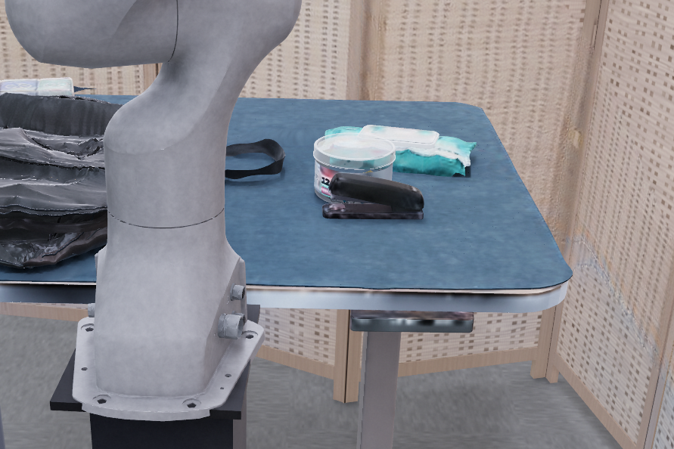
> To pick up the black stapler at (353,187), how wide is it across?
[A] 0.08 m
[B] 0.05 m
B
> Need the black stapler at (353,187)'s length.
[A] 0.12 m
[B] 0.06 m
A
